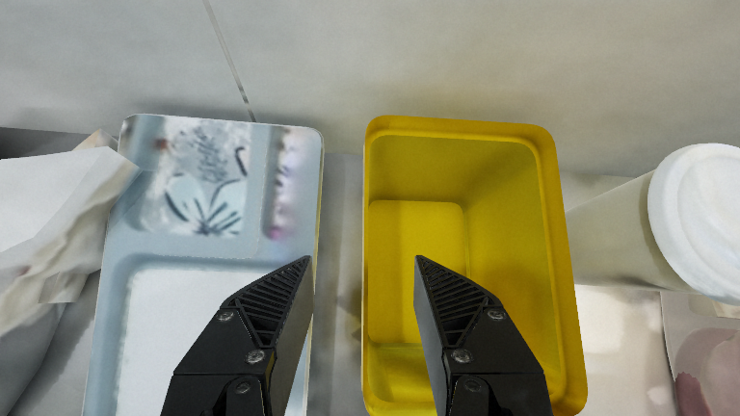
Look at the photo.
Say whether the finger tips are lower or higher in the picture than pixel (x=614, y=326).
higher
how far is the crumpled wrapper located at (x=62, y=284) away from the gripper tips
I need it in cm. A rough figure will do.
21 cm
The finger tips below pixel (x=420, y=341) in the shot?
nope
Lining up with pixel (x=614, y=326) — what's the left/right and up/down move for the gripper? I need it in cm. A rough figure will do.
21 cm to the right and 10 cm down
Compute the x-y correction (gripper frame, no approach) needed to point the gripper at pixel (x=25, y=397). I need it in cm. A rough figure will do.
23 cm to the left and 11 cm down
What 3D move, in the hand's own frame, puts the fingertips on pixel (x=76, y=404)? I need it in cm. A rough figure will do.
19 cm to the left, 11 cm down and 4 cm forward
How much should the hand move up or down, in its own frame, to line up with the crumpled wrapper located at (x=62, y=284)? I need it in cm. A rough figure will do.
3 cm down
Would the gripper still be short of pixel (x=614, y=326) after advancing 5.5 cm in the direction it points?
yep
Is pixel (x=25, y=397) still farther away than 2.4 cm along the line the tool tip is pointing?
yep
